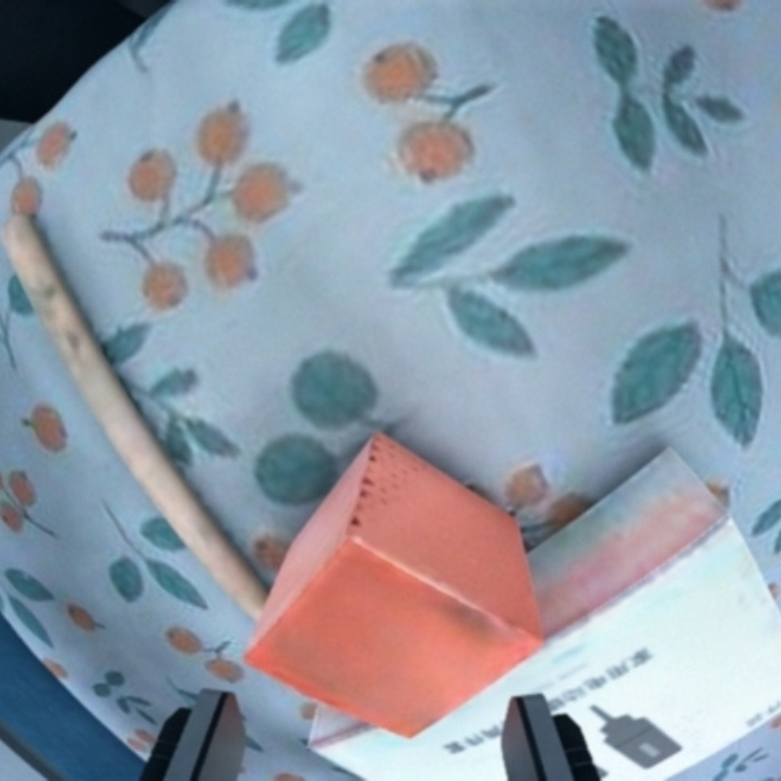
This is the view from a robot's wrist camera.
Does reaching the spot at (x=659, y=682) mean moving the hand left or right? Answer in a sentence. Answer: Relative to my fingers, the spot at (x=659, y=682) is on my right.
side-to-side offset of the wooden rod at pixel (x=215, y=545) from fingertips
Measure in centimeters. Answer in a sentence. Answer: Measured left/right from the fingertips, the wooden rod at pixel (x=215, y=545) sits 6.9 cm to the left.
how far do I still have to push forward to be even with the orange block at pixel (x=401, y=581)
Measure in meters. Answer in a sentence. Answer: In the pointing direction, the distance still to close between the jaws and the orange block at pixel (x=401, y=581) is 0.033 m.
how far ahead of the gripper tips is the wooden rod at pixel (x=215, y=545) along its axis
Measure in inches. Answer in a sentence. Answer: Looking down the gripper's axis, the fingertips are behind the wooden rod at pixel (x=215, y=545) by 3.9 in.
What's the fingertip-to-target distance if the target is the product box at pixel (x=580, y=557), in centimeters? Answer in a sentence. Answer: The product box at pixel (x=580, y=557) is located 10.6 cm from the end effector's fingertips.
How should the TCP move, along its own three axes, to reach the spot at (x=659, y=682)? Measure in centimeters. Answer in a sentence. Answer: Using the gripper's own axes, the move from the fingertips to the spot at (x=659, y=682) is 11.2 cm to the right, 5.3 cm down and 4.7 cm forward.
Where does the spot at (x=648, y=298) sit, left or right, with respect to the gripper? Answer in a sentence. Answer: For alignment with the spot at (x=648, y=298), the direction of travel is right.
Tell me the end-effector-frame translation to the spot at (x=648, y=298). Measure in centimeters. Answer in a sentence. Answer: Using the gripper's own axes, the move from the fingertips to the spot at (x=648, y=298) is 9.6 cm to the right, 9.1 cm up and 8.8 cm forward.
